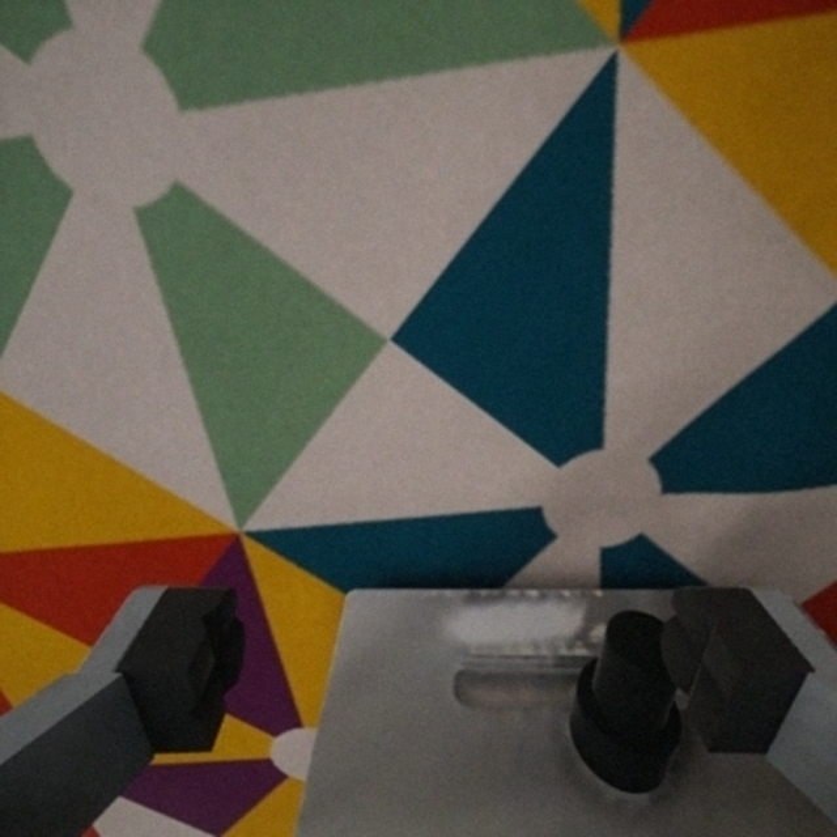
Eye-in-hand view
How close are the fingertips to pixel <624, 438>, distance-wise? A rough figure will do.
11 cm

Which way should you move, and how far in each direction, so you point directly at pixel <237, 73>? A rough figure will do.
left: 5 cm / up: 9 cm

how much to nudge the hand left or right for pixel <527, 478>
A rough figure will do.
right: 3 cm

How far away does pixel <237, 73> sit from the point where this was shot? A rough figure will do.
13 cm

Tell me the along-axis distance from the gripper's tips to pixel <527, 478>. A rough figure will do.
8 cm

